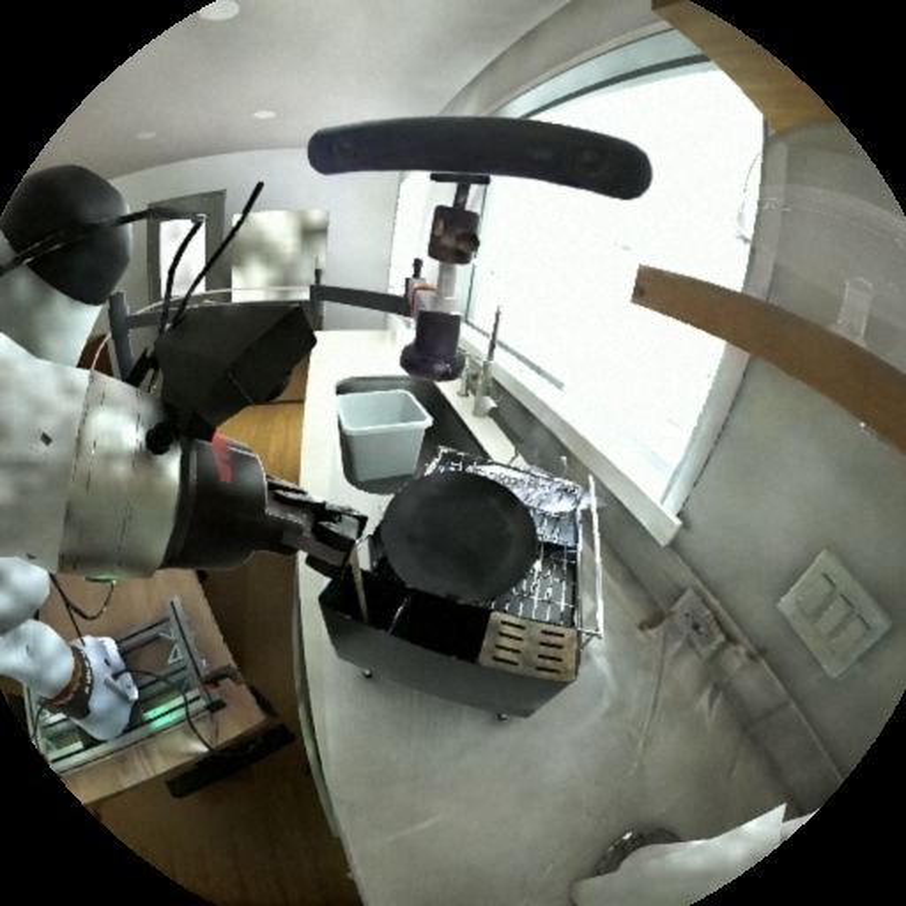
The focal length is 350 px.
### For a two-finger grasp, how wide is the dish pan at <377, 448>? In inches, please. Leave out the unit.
10.5

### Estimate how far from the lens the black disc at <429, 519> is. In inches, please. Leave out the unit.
20.5

